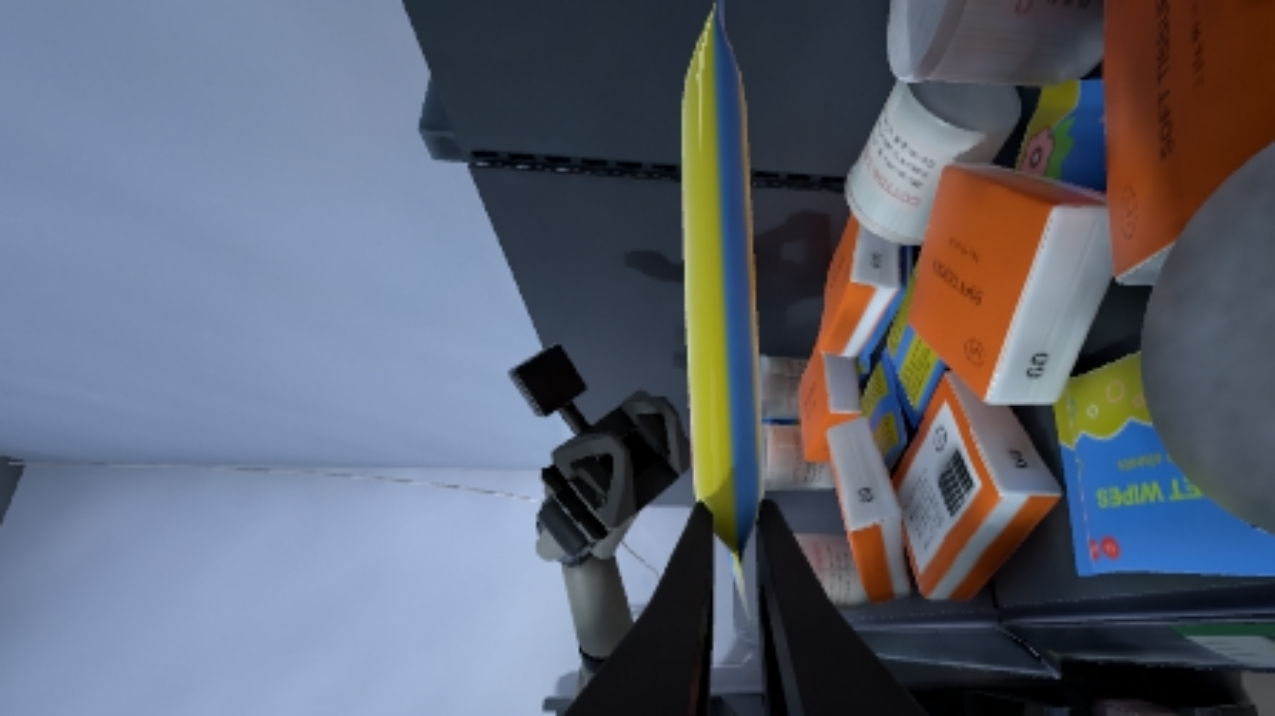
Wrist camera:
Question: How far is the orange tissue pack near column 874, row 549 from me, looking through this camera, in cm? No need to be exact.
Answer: Approx. 38 cm.

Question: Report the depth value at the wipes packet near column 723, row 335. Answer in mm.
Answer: Approx. 105 mm.

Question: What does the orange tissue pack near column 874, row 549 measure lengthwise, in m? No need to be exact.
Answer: Approx. 0.14 m.

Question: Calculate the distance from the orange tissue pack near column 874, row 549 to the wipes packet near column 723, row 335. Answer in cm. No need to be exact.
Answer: Approx. 31 cm.

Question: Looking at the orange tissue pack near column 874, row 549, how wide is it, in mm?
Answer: Approx. 35 mm.

